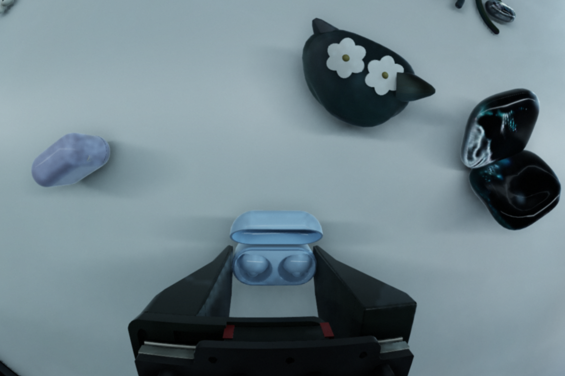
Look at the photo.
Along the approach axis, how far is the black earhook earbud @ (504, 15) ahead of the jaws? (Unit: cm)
1.1 cm
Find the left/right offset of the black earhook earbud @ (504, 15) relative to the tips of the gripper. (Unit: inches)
right 7.9 in
